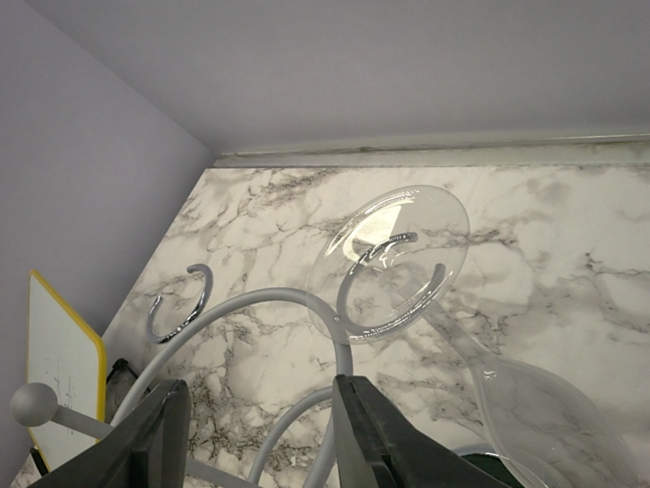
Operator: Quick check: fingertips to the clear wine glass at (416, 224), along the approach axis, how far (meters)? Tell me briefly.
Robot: Looks like 0.093 m.
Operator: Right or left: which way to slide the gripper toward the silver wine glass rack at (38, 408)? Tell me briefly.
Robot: My answer: left.
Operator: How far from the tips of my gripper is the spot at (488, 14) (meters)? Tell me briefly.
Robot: About 0.419 m from the spot at (488, 14).
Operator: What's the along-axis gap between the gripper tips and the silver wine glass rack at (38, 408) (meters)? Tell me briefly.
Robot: The silver wine glass rack at (38, 408) is 0.033 m ahead.
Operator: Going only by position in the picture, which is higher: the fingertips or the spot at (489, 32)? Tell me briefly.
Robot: The spot at (489, 32) is higher in the picture.
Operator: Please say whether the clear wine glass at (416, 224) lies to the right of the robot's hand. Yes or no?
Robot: Yes
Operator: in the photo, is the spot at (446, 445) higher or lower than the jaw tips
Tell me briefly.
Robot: The spot at (446, 445) is lower in the photo.
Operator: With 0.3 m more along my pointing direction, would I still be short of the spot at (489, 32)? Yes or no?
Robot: Yes
